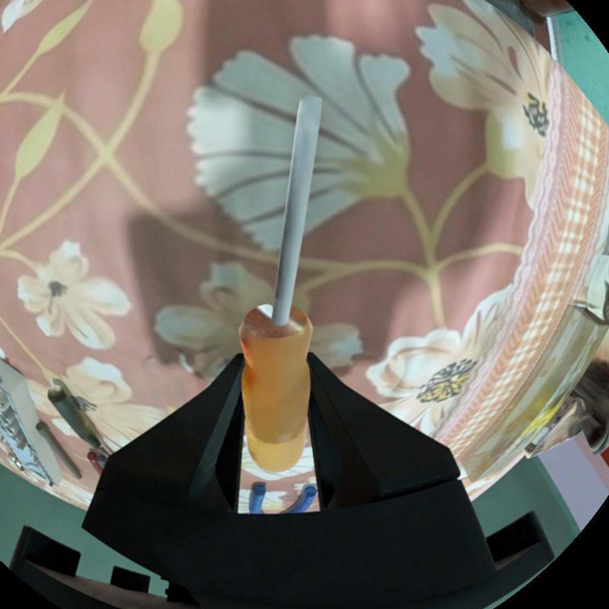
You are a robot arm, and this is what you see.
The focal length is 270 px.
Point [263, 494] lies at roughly 7.0in from the camera.
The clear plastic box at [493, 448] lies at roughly 7.3in from the camera.
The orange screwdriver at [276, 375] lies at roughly 3.4in from the camera.
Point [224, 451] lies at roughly 3.5in from the camera.
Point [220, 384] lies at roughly 3.1in from the camera.
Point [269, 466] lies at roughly 4.5in from the camera.
